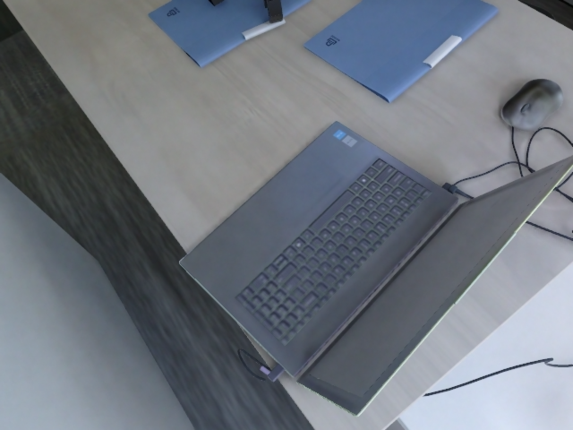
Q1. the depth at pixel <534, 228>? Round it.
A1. 0.73 m

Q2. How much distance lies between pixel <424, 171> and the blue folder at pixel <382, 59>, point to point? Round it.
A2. 0.26 m

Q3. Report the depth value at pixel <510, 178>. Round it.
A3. 0.77 m

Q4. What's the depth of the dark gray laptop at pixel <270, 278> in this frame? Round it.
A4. 0.72 m

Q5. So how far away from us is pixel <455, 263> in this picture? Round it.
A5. 0.54 m

